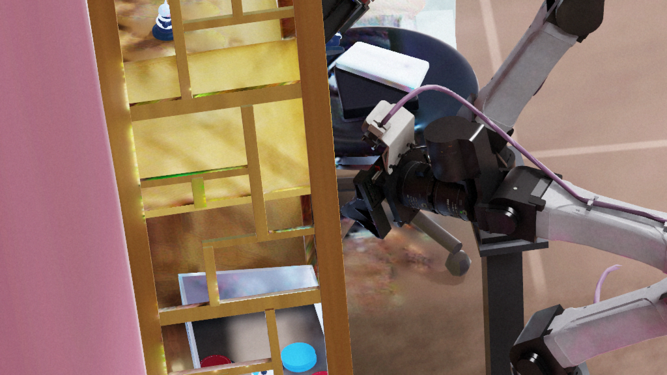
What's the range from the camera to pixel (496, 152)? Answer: about 3.31 metres
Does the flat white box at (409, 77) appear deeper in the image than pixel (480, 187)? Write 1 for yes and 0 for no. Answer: 1
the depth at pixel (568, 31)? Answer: about 3.16 metres
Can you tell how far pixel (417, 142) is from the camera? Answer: about 2.97 metres
